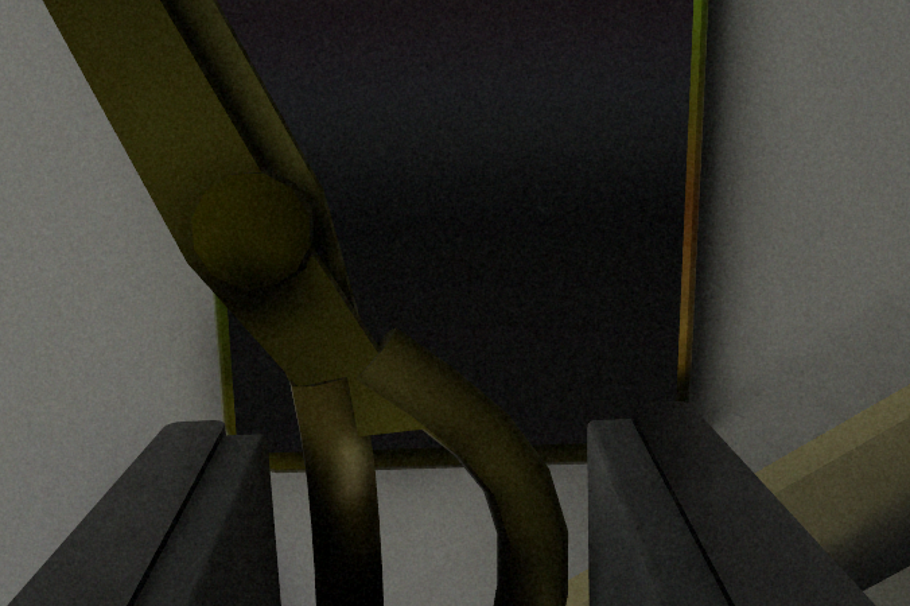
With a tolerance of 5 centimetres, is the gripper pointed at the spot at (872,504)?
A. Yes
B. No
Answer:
B
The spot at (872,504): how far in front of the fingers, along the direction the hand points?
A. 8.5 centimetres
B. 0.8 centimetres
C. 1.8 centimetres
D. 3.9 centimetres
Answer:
A
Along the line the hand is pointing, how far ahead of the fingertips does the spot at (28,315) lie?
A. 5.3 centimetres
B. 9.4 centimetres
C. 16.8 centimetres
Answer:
B
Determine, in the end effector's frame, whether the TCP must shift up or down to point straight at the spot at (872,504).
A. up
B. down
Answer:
B
